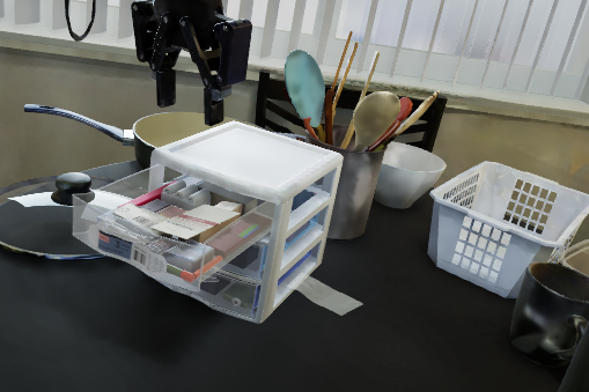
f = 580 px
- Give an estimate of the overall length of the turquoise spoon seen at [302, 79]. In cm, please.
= 12.1
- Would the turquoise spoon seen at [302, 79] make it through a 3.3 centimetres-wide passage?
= no
